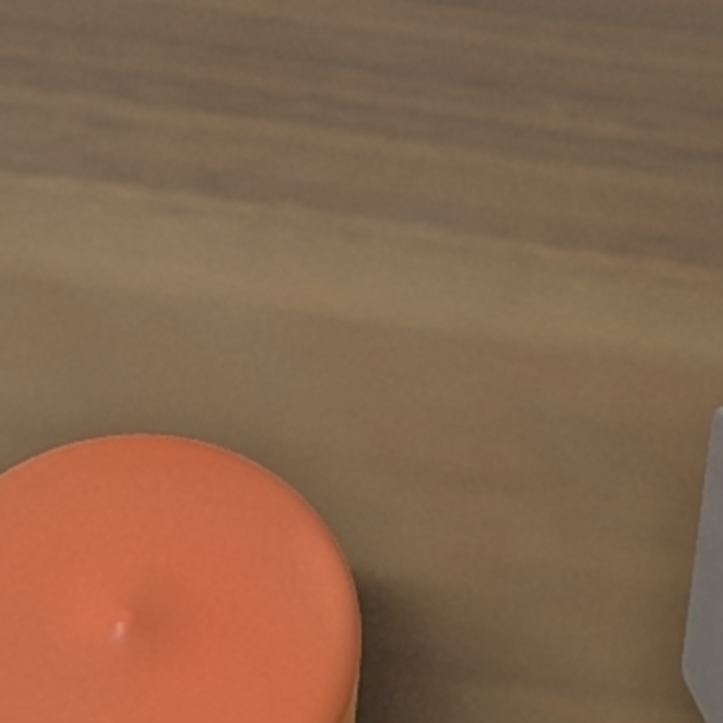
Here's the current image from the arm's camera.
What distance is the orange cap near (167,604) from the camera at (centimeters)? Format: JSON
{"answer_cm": 7.5}
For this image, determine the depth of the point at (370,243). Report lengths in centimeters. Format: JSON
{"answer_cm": 12.7}
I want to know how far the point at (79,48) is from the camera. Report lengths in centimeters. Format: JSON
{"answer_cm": 14.3}
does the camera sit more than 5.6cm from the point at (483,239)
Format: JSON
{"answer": true}
